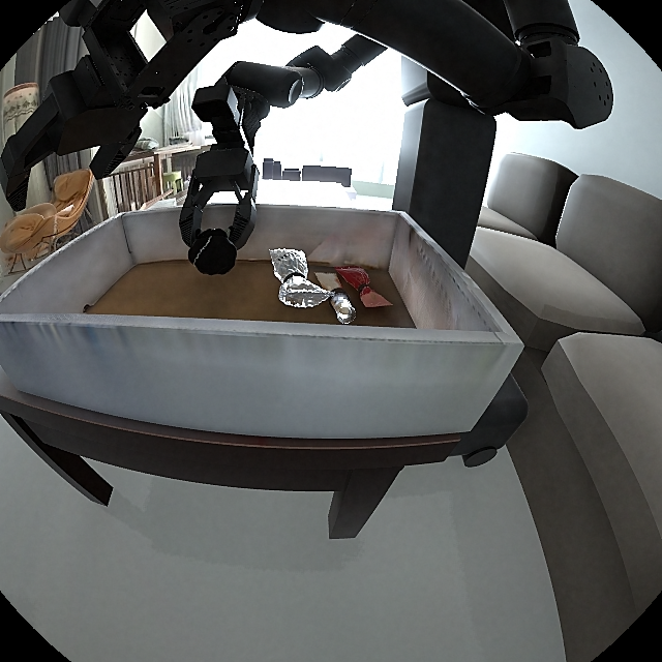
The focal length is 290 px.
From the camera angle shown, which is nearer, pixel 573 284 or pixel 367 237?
pixel 367 237

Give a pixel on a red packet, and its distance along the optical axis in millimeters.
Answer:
[361,283], 388 millimeters

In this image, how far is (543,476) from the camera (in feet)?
1.849

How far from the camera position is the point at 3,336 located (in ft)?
0.488

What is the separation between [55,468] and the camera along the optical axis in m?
0.376

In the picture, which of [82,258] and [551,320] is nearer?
[82,258]

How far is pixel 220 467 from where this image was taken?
1.077ft

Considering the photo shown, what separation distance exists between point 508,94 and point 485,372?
22.6 cm

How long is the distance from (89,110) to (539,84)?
13.13 inches

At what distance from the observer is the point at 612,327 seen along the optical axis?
646 millimetres

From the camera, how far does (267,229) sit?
16.86 inches

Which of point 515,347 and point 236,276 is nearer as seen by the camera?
point 515,347

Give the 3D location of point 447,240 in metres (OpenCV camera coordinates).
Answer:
(0.210, -0.163, 0.478)

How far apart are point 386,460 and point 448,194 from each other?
1.385 ft

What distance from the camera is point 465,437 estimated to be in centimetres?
60.6

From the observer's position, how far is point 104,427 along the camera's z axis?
7.97 inches

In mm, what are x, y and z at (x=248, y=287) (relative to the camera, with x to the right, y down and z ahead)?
(-117, -63, 398)

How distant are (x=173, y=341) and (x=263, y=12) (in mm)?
245
